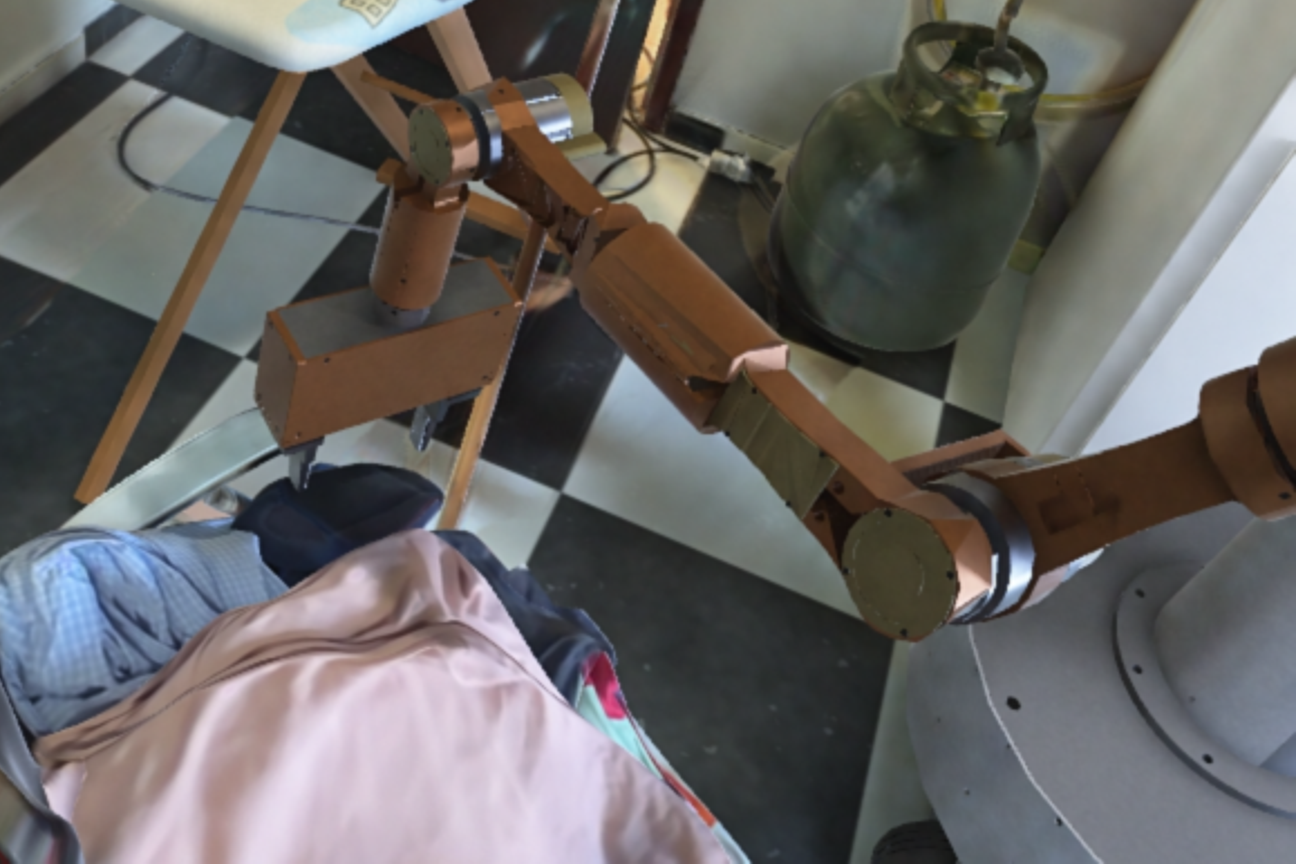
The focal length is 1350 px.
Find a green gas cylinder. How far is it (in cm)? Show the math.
Position in the image: (853, 240)
Edges: (842, 337), (984, 24)
Apparent size = sqrt((984 - 842)**2 + (337 - 24)**2) = 344 px
Physical size ~ 46.0 cm
Depth = focal length * physical size / apparent size = 1350 * 46.0 / 344 = 180.5 cm
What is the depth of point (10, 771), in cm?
57.3
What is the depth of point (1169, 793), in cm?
108.5
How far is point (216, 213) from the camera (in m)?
1.42
